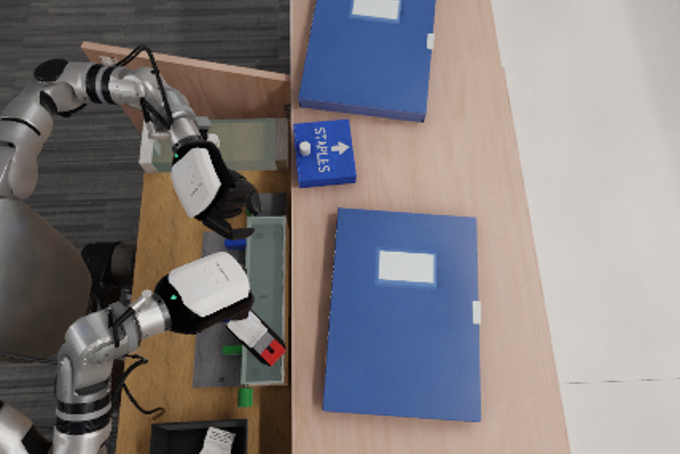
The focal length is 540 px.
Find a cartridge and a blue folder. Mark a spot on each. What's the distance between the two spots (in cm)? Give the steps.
Cartridge: at (255, 333), depth ≈ 85.3 cm
Blue folder: at (360, 42), depth ≈ 102.5 cm
Gap in the image plane ≈ 53.7 cm
Depth gap = 102.5 - 85.3 = 17.2 cm
Straight-line distance = sqrt(gap in the image plane^2 + depth gap^2) = sqrt(53.7^2 + 17.2^2) = 56.4 cm
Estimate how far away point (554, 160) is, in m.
1.141
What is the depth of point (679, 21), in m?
1.284
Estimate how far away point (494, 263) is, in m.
0.911
